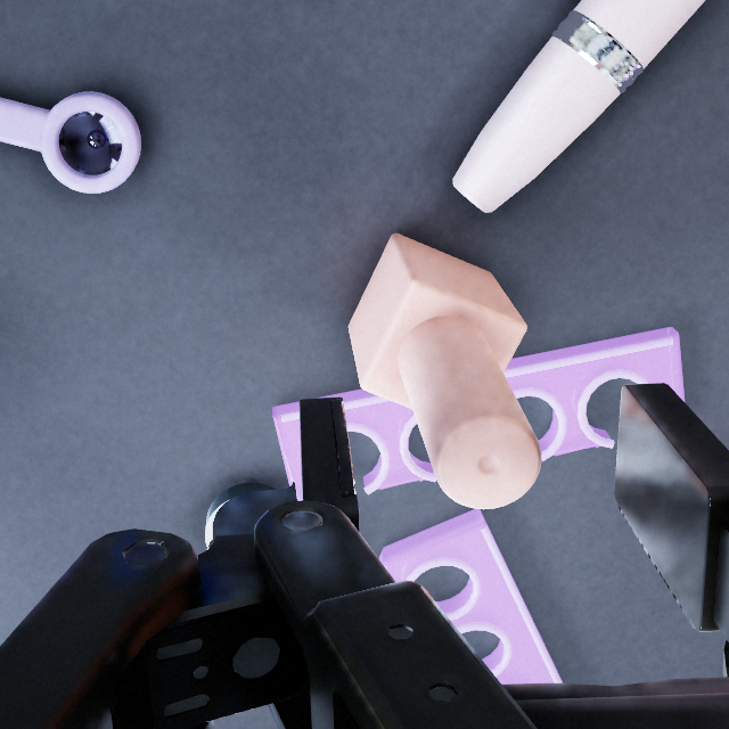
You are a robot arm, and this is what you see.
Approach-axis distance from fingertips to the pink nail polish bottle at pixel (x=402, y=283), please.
Approx. 4.6 cm

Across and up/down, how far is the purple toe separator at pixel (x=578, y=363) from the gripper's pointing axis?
3.6 cm to the right, 1.3 cm down

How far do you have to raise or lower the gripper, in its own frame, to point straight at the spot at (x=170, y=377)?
2.1 cm down

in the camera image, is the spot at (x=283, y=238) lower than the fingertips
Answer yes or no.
No

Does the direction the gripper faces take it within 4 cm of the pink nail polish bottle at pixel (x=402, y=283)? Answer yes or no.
Yes

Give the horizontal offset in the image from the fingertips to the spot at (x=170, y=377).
5.9 cm to the left

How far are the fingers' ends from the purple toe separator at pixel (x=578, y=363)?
Approx. 8.0 cm

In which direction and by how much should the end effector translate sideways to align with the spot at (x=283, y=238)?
3.2 cm to the left

